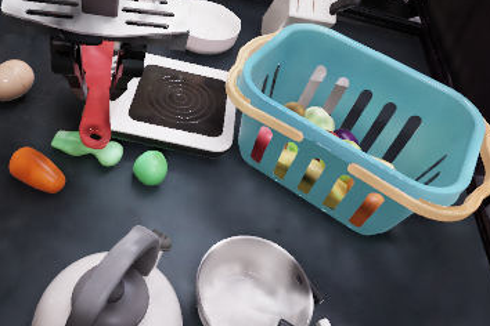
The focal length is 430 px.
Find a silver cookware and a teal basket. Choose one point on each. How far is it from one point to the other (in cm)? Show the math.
Silver cookware: at (249, 283), depth ≈ 41.4 cm
Teal basket: at (384, 78), depth ≈ 49.9 cm
Offset in the image plane ≈ 27.2 cm
Depth offset = 49.9 - 41.4 = 8.5 cm
Straight-line distance = √(offset in the image plane² + depth offset²) = √(27.2² + 8.5²) = 28.5 cm
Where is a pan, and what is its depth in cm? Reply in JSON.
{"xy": [215, 20], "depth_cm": 70.8}
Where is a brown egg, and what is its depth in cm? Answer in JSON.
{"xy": [13, 84], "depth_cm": 49.8}
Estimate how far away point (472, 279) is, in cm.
46.6
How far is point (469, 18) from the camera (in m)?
0.707
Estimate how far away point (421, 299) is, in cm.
43.9
